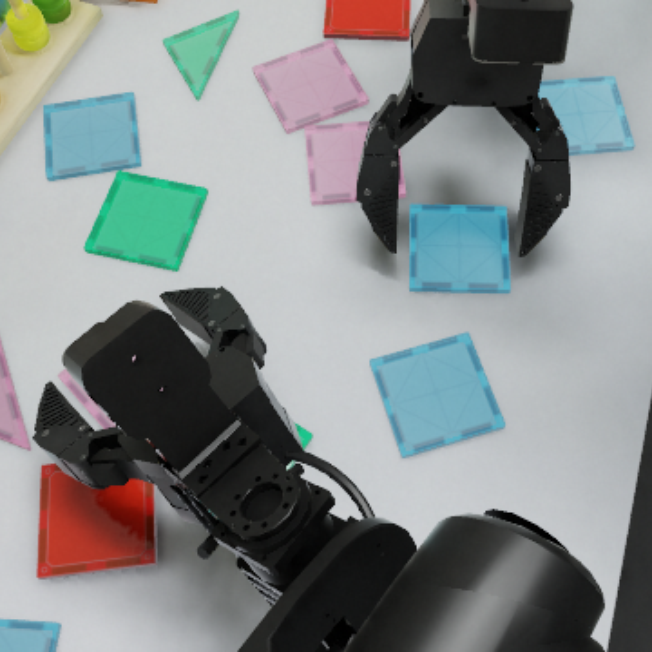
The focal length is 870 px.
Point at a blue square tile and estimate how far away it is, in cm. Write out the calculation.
Position in the image: (437, 263)
Edge pixels: (409, 248), (508, 248)
Size in pixels = 508 - 409 = 99 px
True size ≈ 7.5 cm
Distance = focal length * true size / size in pixels = 870 * 7.5 / 99 = 65.9 cm
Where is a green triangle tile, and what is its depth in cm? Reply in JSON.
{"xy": [189, 49], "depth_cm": 74.9}
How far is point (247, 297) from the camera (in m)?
0.647
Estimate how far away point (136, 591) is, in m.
0.553
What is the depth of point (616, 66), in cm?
74.5
